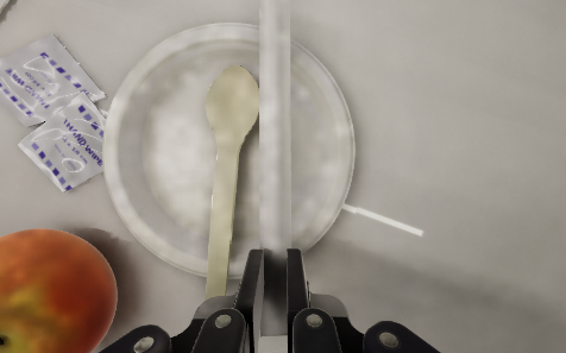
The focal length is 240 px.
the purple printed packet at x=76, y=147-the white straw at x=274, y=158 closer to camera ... the white straw
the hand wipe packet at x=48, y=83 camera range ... 15.8 centimeters
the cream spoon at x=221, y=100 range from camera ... 15.3 centimeters
